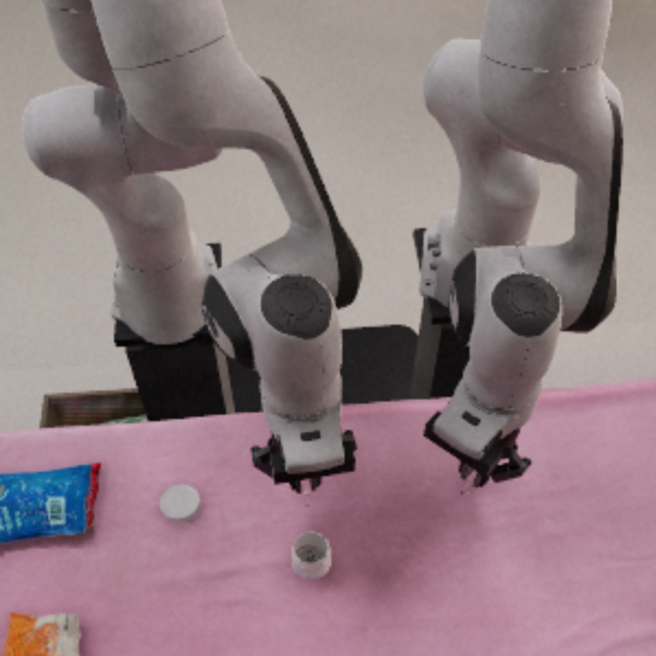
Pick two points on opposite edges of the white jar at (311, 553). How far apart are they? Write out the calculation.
True size ≈ 6.1 cm
Opposite edges: (311, 530), (311, 578)
Size in pixels = 578 − 530 = 48 px
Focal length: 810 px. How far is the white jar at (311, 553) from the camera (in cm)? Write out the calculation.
Distance = focal length × true size / size in pixels = 810 × 6.1 / 48 = 102.9 cm
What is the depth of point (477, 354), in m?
0.863
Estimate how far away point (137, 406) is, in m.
1.858
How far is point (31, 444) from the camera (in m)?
1.185
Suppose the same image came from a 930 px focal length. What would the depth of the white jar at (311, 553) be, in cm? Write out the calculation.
Distance = focal length × true size / size in pixels = 930 × 6.1 / 48 = 118.2 cm
